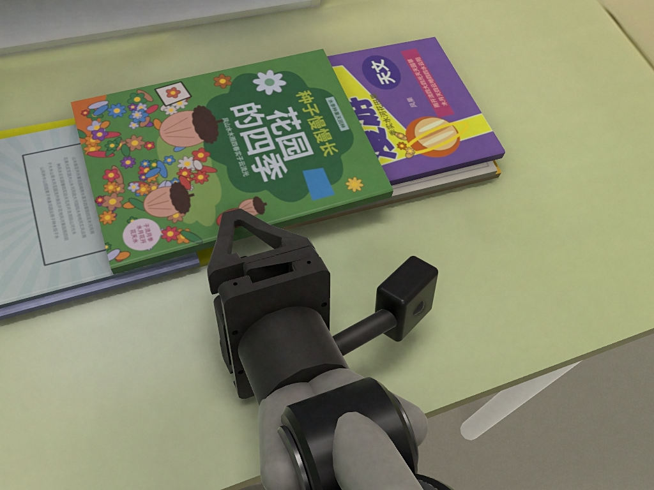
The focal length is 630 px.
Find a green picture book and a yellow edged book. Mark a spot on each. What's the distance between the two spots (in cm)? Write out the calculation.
Green picture book: pixel (183, 184), depth ≈ 47.5 cm
Yellow edged book: pixel (333, 216), depth ≈ 51.2 cm
Difference in the image plane ≈ 11.5 cm
Depth difference = 51.2 - 47.5 = 3.7 cm
Straight-line distance = sqrt(difference in the image plane^2 + depth difference^2) = sqrt(11.5^2 + 3.7^2) = 12.1 cm
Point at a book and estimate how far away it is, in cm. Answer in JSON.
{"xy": [173, 266], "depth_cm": 46.1}
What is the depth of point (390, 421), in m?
0.291
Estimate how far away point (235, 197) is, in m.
0.473
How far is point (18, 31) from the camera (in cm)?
56.4
